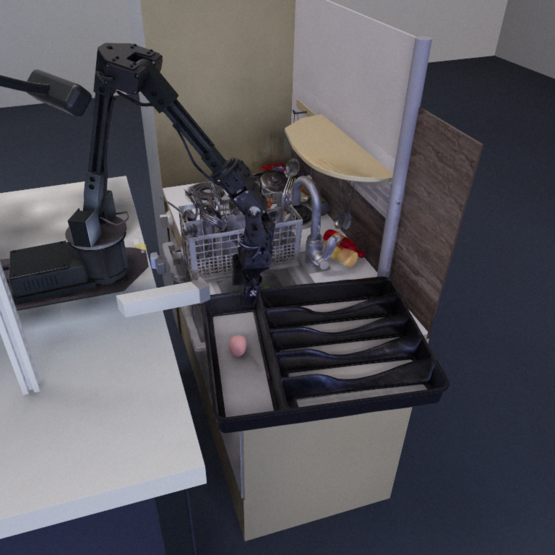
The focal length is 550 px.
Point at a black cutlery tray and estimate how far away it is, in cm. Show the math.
Pixel: (300, 359)
Opposite edges: (207, 365), (423, 335)
Size in pixels = √((423 − 207)² + (365 − 335)²) = 218 px
Real size ≈ 37.8 cm
Distance from the camera = focal length × real size / size in pixels = 550 × 37.8 / 218 = 95.4 cm
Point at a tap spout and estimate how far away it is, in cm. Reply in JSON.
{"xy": [316, 209], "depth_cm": 112.8}
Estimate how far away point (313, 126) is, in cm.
124.1
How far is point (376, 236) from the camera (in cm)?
115.2
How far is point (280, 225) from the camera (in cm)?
112.5
